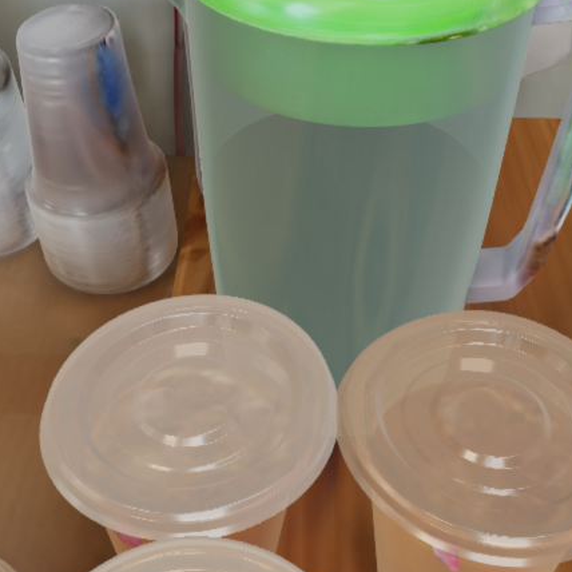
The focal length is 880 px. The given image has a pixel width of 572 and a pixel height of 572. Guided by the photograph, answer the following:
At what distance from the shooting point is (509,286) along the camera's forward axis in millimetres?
388

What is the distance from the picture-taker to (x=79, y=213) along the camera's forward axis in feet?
1.756

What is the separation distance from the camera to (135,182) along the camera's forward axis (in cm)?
53.9

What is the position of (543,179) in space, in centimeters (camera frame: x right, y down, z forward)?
(10.8, -4.5, 36.9)

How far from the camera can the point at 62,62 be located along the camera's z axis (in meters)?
0.470

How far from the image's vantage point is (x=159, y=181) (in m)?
0.555

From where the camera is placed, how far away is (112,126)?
1.668 feet

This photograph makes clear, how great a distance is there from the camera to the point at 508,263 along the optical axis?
1.287ft

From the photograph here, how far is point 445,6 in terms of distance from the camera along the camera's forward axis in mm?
270

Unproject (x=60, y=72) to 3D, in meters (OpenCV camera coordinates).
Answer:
(-0.125, -0.118, 0.474)

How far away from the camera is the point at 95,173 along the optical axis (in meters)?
0.520

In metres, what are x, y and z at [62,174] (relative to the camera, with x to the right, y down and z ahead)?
(-0.134, -0.068, 0.520)
